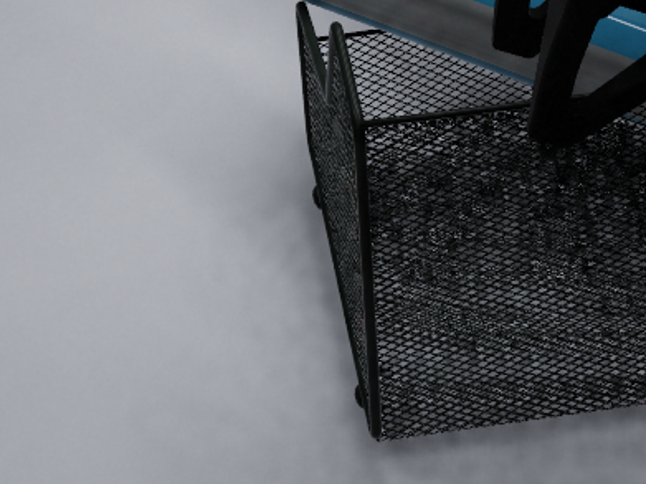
At what distance from the camera does the spot at x=80, y=281 appear?
A: 1.071 meters
B: 0.490 meters
A
is the spot at x=90, y=35 behind the black wire mesh basket seen at x=329, y=116 depth-wise
A: No
B: Yes
B
How far from the black wire mesh basket seen at x=329, y=116 is the spot at x=357, y=245?
A: 0.276 meters
B: 0.064 meters
C: 0.133 meters
B
Distance, the spot at x=318, y=200 to the spot at x=90, y=35?
A: 0.083 meters
B: 0.150 meters
B
Quick one: depth of the spot at x=318, y=200?
A: 1.086 meters
B: 0.277 meters
C: 0.549 meters
A
Depth comparison between the spot at x=357, y=245 and the spot at x=235, y=86: which is farther?
A: the spot at x=235, y=86
B: the spot at x=357, y=245
A
So how far is the spot at x=258, y=387 from the spot at x=288, y=354, in meters?
0.019 meters.
